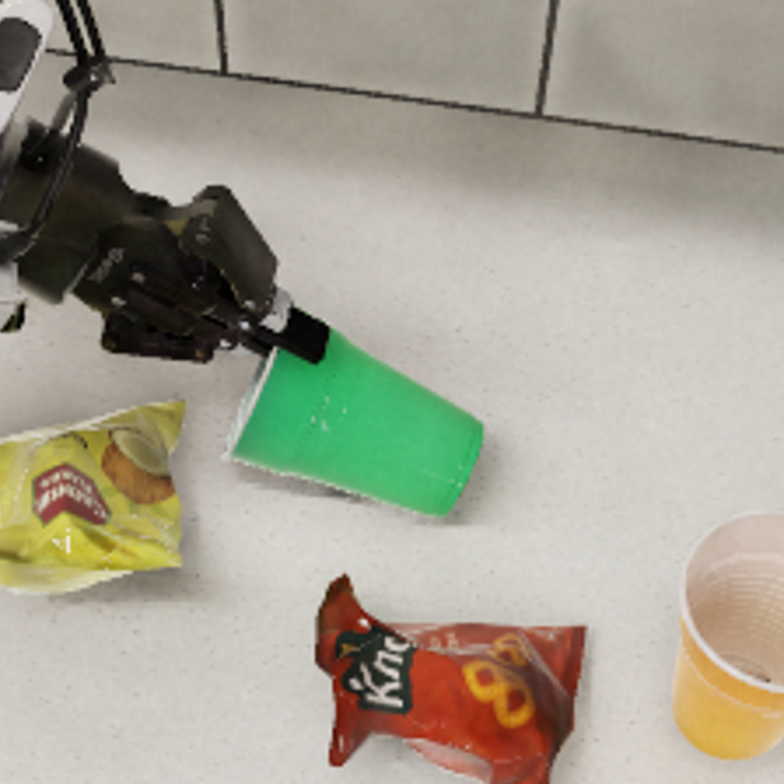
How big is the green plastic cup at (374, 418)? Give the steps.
Real size ~ 12.4 cm
Endpoints: (249, 384), (479, 447)
Apparent size = sqrt((479 - 249)**2 + (447 - 384)**2) = 238 px
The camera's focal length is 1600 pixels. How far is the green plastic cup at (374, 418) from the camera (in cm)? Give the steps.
Depth = focal length * real size / apparent size = 1600 * 12.4 / 238 = 83.4 cm
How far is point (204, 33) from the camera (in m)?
1.00
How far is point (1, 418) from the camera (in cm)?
90.3
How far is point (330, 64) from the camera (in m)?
1.00
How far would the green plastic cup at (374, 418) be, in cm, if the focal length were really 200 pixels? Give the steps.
Depth = focal length * real size / apparent size = 200 * 12.4 / 238 = 10.4 cm
